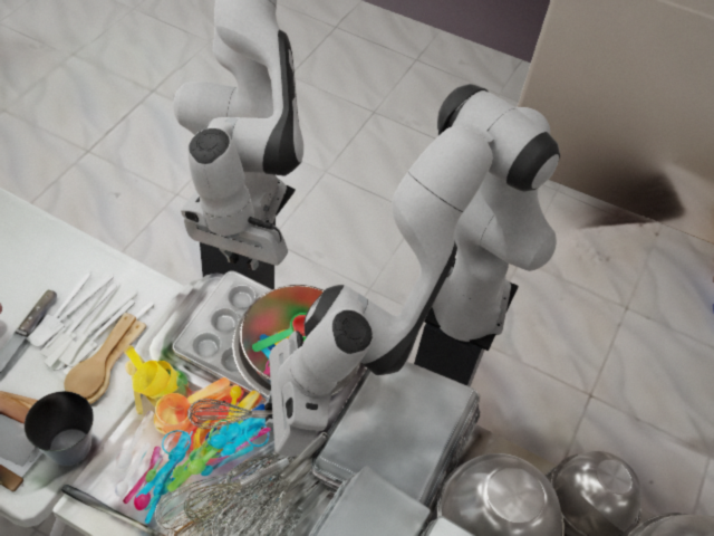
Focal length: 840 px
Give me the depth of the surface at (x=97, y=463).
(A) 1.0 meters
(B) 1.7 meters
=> B
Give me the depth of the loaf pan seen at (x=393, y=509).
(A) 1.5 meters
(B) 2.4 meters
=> A
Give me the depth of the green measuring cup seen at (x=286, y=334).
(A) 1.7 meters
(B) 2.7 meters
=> A
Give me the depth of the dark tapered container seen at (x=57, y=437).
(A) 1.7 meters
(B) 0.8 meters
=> A
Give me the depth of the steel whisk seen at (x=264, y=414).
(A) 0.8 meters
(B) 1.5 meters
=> B
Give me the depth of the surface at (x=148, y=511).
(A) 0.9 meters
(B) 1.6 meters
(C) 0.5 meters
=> B
